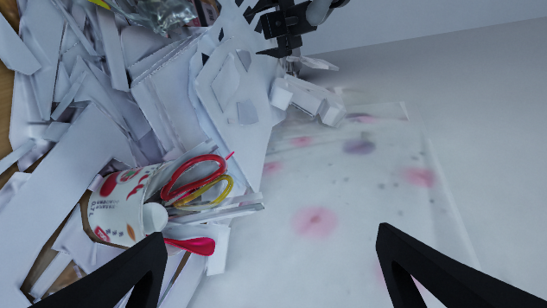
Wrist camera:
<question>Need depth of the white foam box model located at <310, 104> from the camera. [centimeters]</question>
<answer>94.7 cm</answer>
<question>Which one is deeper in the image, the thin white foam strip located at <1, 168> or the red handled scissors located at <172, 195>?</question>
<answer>The red handled scissors</answer>
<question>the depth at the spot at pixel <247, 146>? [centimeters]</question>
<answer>65.1 cm</answer>
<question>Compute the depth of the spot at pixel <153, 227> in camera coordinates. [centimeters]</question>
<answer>32.3 cm</answer>
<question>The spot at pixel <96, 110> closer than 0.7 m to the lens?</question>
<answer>Yes</answer>
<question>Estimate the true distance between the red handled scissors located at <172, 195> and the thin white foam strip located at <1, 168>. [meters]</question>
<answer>0.166 m</answer>
